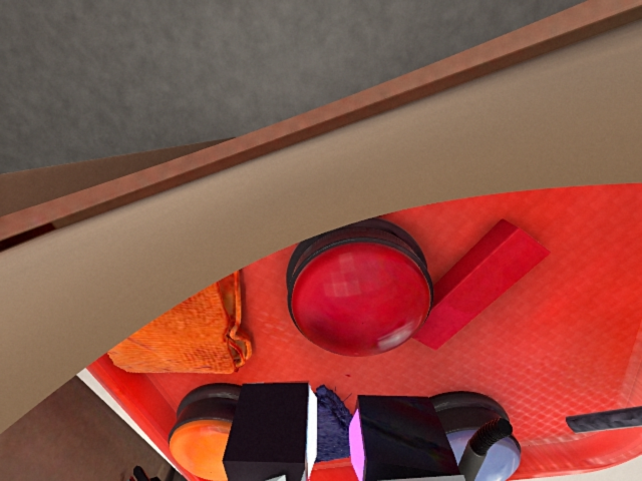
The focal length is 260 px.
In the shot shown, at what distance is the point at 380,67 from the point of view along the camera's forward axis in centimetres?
74.9

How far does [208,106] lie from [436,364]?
892mm

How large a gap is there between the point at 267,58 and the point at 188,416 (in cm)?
85.3

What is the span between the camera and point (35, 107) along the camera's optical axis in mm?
796

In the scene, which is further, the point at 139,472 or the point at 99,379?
the point at 99,379

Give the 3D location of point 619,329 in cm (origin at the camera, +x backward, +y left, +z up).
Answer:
(-16.9, -19.4, -5.8)

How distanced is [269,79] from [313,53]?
0.14 m

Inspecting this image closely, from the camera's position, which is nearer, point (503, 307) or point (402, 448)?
point (402, 448)

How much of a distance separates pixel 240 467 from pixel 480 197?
0.494ft

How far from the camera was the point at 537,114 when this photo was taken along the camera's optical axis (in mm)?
28

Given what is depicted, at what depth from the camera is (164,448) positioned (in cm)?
21.0

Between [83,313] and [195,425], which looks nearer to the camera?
[83,313]

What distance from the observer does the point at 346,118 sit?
0.17 m

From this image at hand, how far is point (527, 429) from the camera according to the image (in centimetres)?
21.5

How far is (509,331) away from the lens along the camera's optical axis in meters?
0.17

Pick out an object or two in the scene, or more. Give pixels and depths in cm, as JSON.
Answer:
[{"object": "red block", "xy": [499, 260], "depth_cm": 13.4}, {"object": "red button", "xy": [347, 280], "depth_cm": 11.8}]

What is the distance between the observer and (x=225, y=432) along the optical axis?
178 millimetres

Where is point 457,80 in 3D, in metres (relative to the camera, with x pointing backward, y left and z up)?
(-0.161, -0.085, 0.099)
